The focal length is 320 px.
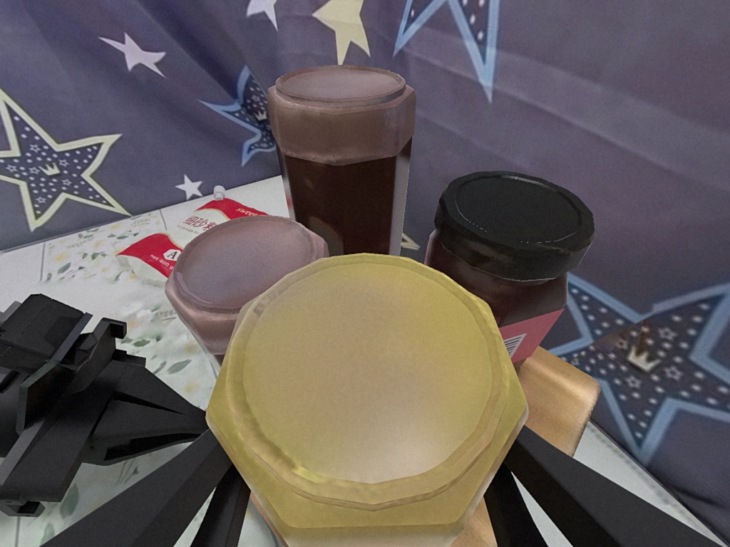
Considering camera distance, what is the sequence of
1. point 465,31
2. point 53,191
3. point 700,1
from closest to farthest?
point 700,1, point 465,31, point 53,191

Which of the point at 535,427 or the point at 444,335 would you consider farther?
the point at 535,427

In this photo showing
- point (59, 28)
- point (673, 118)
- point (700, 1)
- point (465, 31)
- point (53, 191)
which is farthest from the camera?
point (53, 191)

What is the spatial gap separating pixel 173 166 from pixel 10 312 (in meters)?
0.460

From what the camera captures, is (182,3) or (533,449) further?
(182,3)

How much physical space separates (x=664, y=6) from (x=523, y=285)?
148mm

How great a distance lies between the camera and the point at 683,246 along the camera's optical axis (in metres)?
0.193

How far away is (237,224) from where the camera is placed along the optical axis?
0.155 m

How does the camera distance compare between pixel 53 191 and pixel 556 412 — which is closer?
pixel 556 412

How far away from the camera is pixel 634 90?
16.3 centimetres

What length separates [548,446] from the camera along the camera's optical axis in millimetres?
72

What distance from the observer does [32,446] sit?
159mm

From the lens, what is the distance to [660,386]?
24.1cm

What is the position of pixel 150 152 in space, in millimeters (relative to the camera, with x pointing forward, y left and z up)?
(498, 337, 191)

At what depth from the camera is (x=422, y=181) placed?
323mm

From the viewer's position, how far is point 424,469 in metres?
0.053

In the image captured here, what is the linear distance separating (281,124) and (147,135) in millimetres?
483

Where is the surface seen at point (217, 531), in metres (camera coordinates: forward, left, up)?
(0.080, 0.037, -0.065)

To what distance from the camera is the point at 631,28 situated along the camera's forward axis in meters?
0.153

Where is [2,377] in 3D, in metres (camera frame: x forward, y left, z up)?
(0.167, 0.192, -0.055)

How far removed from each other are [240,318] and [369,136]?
0.312 ft

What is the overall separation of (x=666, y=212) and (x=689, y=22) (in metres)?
0.097

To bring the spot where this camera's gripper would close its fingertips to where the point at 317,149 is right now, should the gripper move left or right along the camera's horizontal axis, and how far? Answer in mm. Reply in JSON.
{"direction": "left", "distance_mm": 21}

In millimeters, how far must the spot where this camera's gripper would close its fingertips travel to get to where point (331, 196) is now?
94

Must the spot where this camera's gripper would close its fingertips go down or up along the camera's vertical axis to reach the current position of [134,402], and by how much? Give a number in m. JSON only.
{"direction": "down", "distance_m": 0.036}

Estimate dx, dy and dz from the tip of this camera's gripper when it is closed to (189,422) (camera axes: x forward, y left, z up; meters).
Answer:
(0.103, 0.116, -0.054)
